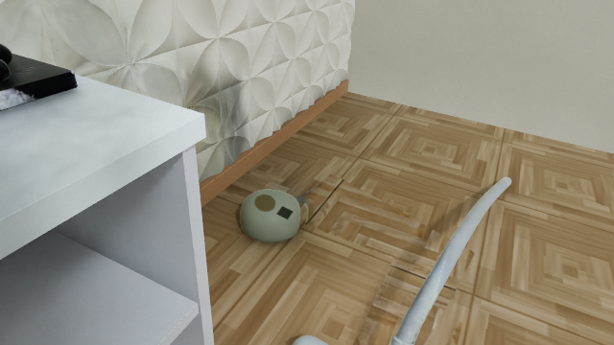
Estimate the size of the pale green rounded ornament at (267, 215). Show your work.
Real span: about 15.5 cm
Endpoints: (239, 215), (300, 215)
Apparent span = 300 - 239 = 61 px
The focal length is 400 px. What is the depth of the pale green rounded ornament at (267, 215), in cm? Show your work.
Depth = focal length * real span / apparent span = 400 * 15.5 / 61 = 101.6 cm
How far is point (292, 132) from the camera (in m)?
1.521
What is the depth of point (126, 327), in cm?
44.9
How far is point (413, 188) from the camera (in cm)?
127.5
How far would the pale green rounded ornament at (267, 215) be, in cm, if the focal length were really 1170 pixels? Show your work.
Depth = focal length * real span / apparent span = 1170 * 15.5 / 61 = 297.3 cm
